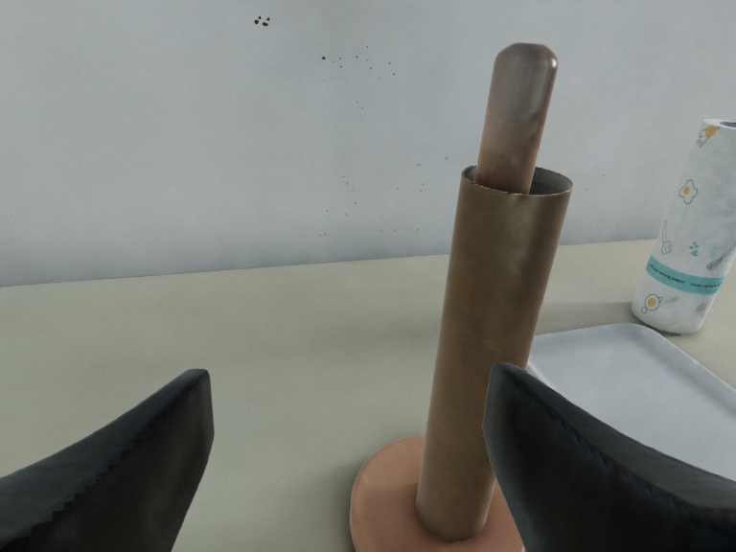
Is the spot at pixel (459, 346) less than 3 inches from where the fingers end? no
L/R offset to the empty brown cardboard tube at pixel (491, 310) from the tips? Maybe 2.6 inches to the right.
Determine the lateral and vertical displacement of the end effector required to align it with the spot at pixel (191, 531) in the tool frame. 4.6 inches to the left and 8.3 inches down to line up with the spot at pixel (191, 531).
Should you shift left or right to be lined up with the spot at pixel (456, 372)? Hmm, right.
